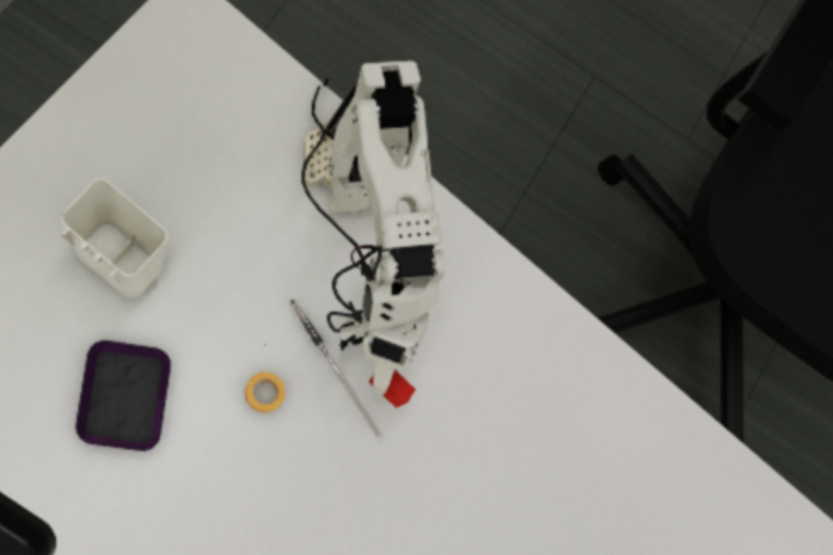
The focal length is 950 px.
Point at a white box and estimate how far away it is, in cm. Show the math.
Location: (140, 244)
Endpoints: (73, 202), (158, 274)
Size in the image = √((158 − 73)² + (274 − 202)²) = 111 px
Actual size ≈ 11.7 cm
Depth = focal length × actual size / size in the image = 950 × 11.7 / 111 = 100.1 cm
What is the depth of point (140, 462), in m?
0.99
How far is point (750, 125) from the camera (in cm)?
144.4
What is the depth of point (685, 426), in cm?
109.3
